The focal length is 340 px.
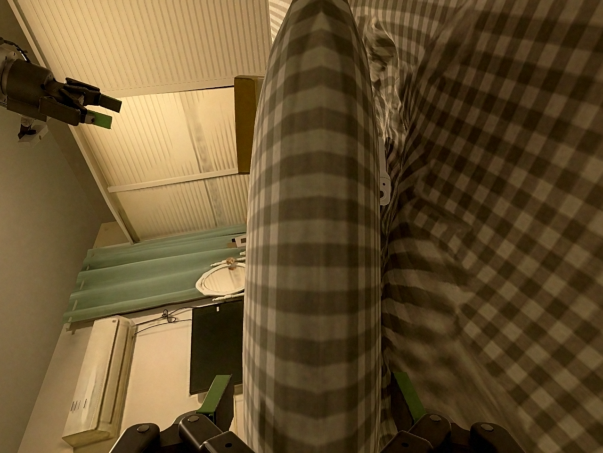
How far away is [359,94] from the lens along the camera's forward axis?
0.585 ft

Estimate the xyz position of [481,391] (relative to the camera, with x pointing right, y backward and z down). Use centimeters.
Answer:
(12.6, -23.4, 11.5)

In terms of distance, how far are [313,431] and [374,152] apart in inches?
5.89

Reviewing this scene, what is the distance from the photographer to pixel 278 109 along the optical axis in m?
0.18

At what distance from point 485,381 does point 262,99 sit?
24.2 cm

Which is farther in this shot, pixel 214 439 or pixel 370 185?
pixel 370 185

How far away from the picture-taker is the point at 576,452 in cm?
18.7

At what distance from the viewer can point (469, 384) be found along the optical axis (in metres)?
0.24

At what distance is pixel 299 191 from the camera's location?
15.8 cm

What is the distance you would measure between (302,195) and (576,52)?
0.509ft

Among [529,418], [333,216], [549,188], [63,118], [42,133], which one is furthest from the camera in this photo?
[42,133]

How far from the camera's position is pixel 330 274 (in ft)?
0.49

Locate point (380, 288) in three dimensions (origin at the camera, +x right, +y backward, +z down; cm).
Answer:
(5.2, -22.2, 4.1)

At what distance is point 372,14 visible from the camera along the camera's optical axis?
1.182 ft

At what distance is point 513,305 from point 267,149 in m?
0.18

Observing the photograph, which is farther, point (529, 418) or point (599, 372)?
point (529, 418)

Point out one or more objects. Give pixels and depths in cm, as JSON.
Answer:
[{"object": "pillow", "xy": [296, 205], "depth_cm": 15.8}]

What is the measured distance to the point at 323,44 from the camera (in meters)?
0.16
